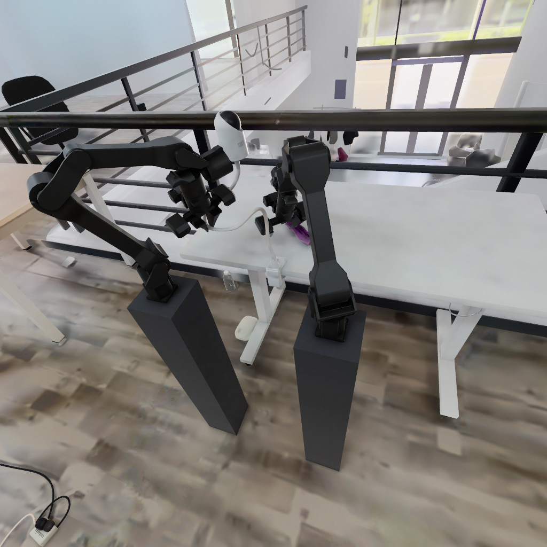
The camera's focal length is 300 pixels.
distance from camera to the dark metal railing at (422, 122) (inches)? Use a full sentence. The distance from the camera to the dark metal railing at (422, 122) is 46.8in.
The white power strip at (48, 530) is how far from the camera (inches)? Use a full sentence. The distance between the lens and the white power strip at (48, 530) is 45.6in.
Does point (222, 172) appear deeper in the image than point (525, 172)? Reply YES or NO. NO
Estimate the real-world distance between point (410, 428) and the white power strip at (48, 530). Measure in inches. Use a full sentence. The segment joining point (410, 428) and the white power strip at (48, 530) has a length of 59.1in.
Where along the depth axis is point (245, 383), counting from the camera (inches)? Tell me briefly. The camera's distance to point (245, 383) comes out to 60.5in.
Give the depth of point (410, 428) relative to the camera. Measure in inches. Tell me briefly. Looking through the camera, point (410, 428) is about 51.6in away.
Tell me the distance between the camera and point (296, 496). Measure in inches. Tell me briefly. The depth at point (296, 496) is 46.3in.
